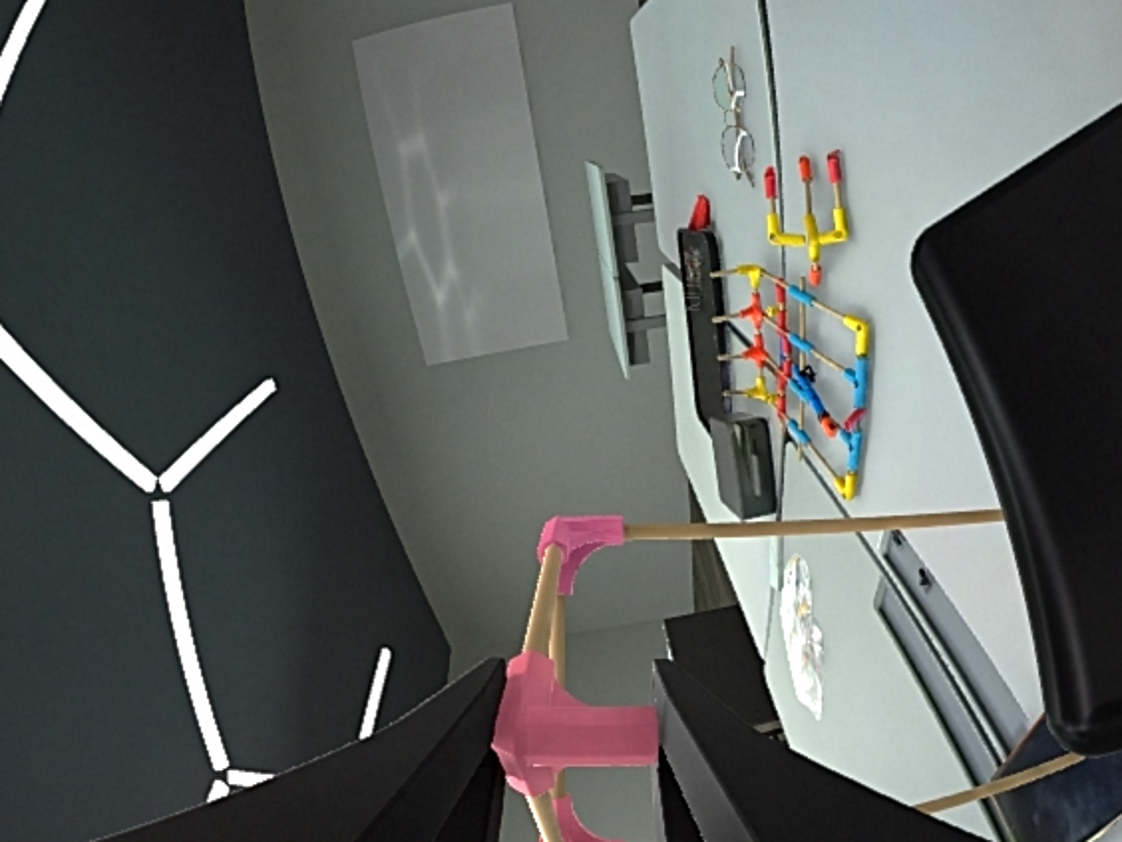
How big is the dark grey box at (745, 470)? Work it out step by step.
Real span ≈ 13.8 cm
Opposite edges: (737, 412), (752, 519)
Span in the image = √((752 − 737)² + (519 − 412)²) = 108 px
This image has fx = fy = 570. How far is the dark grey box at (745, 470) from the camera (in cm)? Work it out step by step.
Distance = focal length × real span ÷ span in the image = 570 × 13.8 ÷ 108 = 72.8 cm
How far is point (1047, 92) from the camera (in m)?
0.15
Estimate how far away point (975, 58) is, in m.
0.19
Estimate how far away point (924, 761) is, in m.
0.35
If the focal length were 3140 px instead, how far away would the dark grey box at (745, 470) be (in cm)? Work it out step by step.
Distance = focal length × real span ÷ span in the image = 3140 × 13.8 ÷ 108 = 401.2 cm
